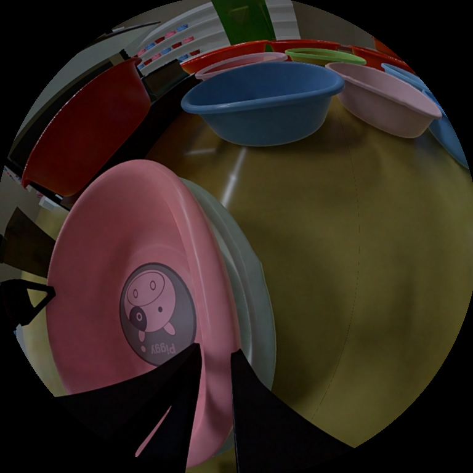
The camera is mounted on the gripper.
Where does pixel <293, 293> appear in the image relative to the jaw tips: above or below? In the image, pixel <293, 293> is above the jaw tips.
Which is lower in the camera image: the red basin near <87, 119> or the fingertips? The fingertips are lower in the camera image.
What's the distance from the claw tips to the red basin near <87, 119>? Distance from the claw tips to the red basin near <87, 119> is estimated at 0.403 m.
